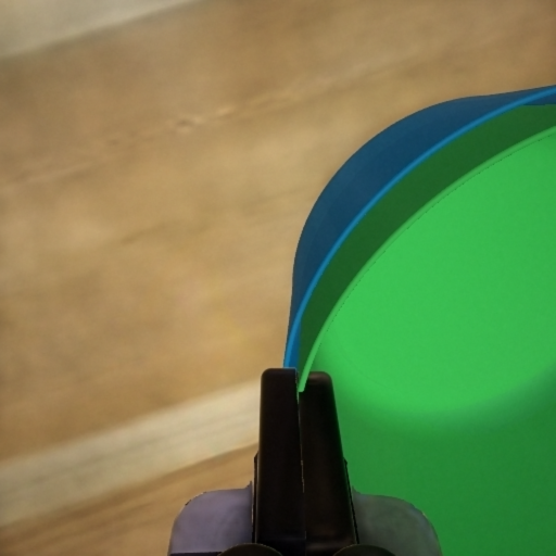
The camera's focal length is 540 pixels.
**Guess how far point [214, 267] is from the lens. Report lengths in inches. Tell me briefly.**
Somewhere near 5.9 in.

**Guess how far point [4, 405] is from the lens. Report lengths in inches. Tell me briefly.**
The depth is 6.2 in.

**Judging from the image, how far is the blue bowl @ [373, 162] from point [429, 58]? Report lengths in inches. Tell me briefly.**
Estimated: 1.5 in.

**Compute the depth of the blue bowl @ [373, 162] in camera coordinates. Report lengths in inches. Tell me briefly.**
Roughly 4.5 in from the viewpoint.

